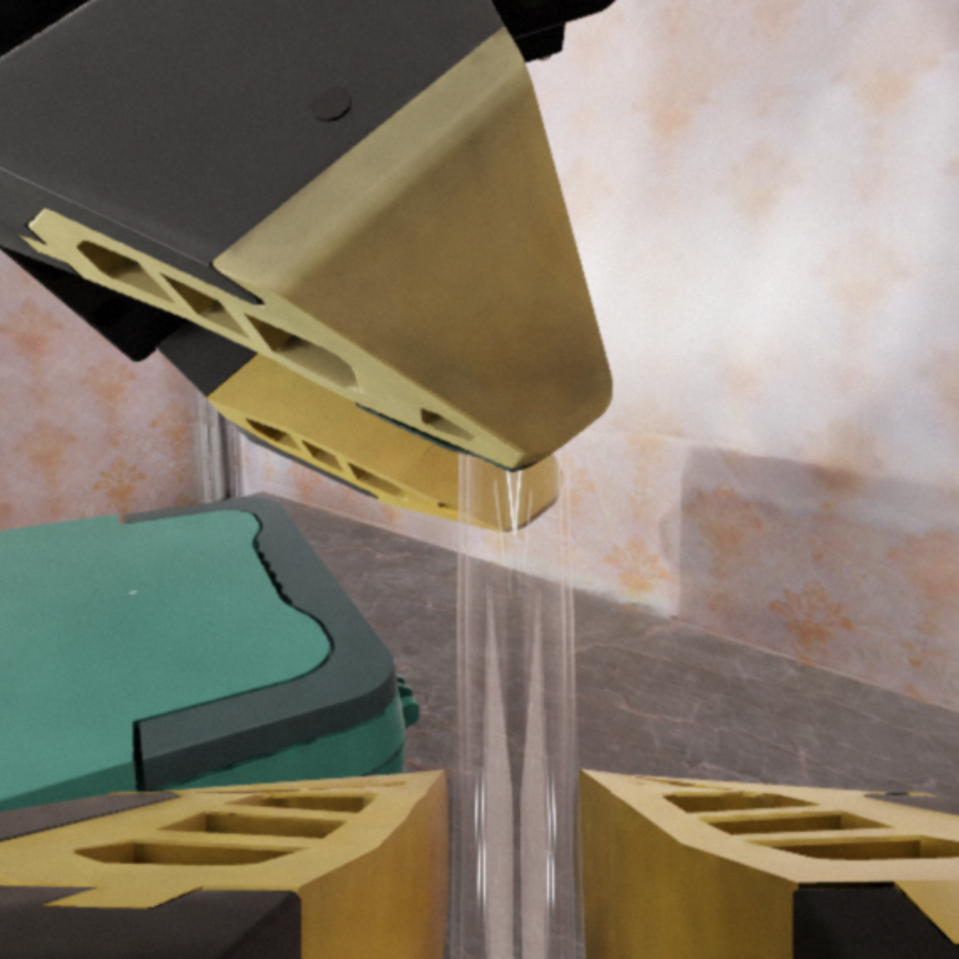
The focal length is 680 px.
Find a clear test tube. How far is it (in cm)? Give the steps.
Location: (524, 551)
Endpoints: (455, 702), (575, 702)
Apparent span = 575 - 455 = 120 px
Physical span ~ 1.4 cm
Depth = focal length * physical span / apparent span = 680 * 1.4 / 120 = 7.9 cm
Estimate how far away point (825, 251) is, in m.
0.461
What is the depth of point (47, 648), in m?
0.228
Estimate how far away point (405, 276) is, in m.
0.064
